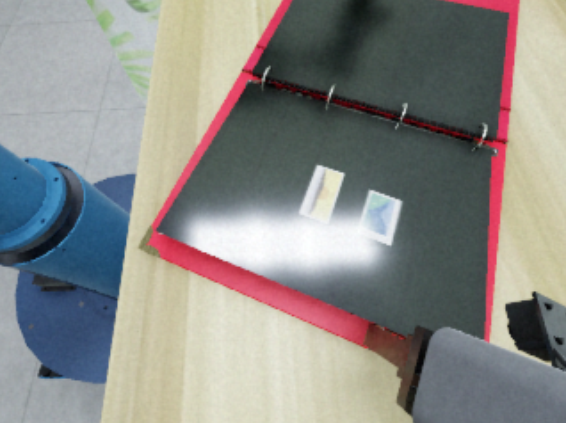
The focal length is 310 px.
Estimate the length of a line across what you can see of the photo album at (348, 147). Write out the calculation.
Physical span ≈ 32.6 cm
Edge pixels: (210, 123), (503, 175)
Span in the image = √((503 − 210)² + (175 − 123)²) = 298 px
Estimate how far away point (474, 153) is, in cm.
33.0
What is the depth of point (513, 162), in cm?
33.9
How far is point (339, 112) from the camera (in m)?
0.363
